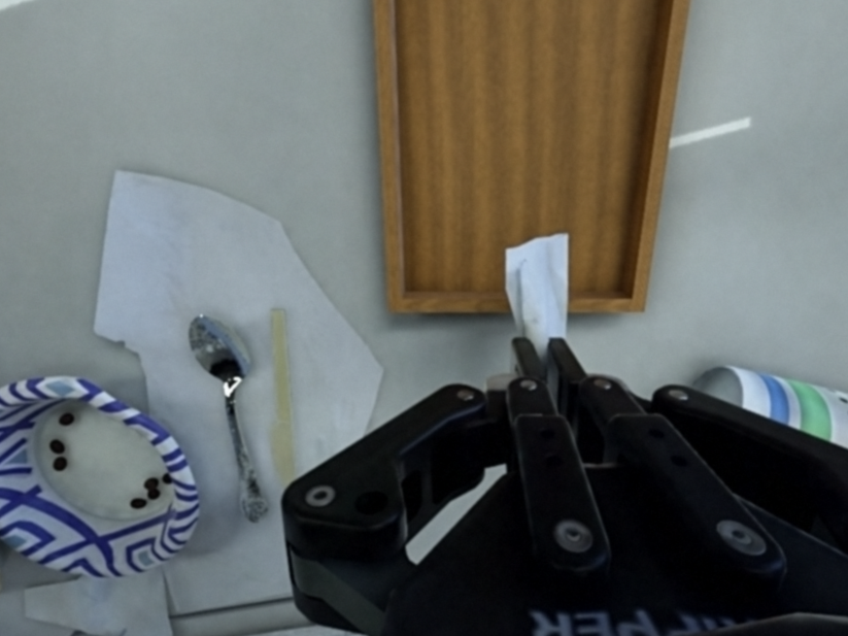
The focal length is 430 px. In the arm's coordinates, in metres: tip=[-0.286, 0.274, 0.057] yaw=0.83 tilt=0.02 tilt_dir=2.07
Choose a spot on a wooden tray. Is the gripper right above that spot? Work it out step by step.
Wooden tray: at (553, 91)
Where the gripper would land: (507, 300)
Gap right in the image ≈ 0.022 m
Gap up in the image ≈ 0.112 m
Image right, in the arm's axes = (cos(yaw), sin(yaw)) = (cos(0.83), sin(0.83)) = (0.675, 0.738)
Image up, in the arm's axes = (-sin(yaw), cos(yaw)) = (-0.738, 0.675)
Move = gap right * image right + gap up * image up = 0.022 * (0.675, 0.738) + 0.112 * (-0.738, 0.675) = (-0.068, 0.092) m
New position = tip + move = (-0.286, 0.274) + (-0.068, 0.092) = (-0.354, 0.366) m
Length of the move = sqrt((-0.068)^2 + 0.092^2) = 0.114 m
Lined up (within 0.02 m)? 0.114 >= 0.02, so no
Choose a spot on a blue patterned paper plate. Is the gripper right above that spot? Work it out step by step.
Blue patterned paper plate: at (120, 538)
Where the gripper would land: (507, 300)
Gap right in the image ≈ -0.273 m
Gap up in the image ≈ -0.183 m
Image right, in the arm's axes = (cos(yaw), sin(yaw)) = (cos(0.83), sin(0.83)) = (0.675, 0.738)
Image up, in the arm's axes = (-sin(yaw), cos(yaw)) = (-0.738, 0.675)
Move = gap right * image right + gap up * image up = -0.273 * (0.675, 0.738) + (-0.183) * (-0.738, 0.675) = (-0.049, -0.325) m
New position = tip + move = (-0.286, 0.274) + (-0.049, -0.325) = (-0.335, -0.051) m
Length of the move = sqrt((-0.049)^2 + (-0.325)^2) = 0.329 m
Lined up (within 0.02 m)? 0.329 >= 0.02, so no
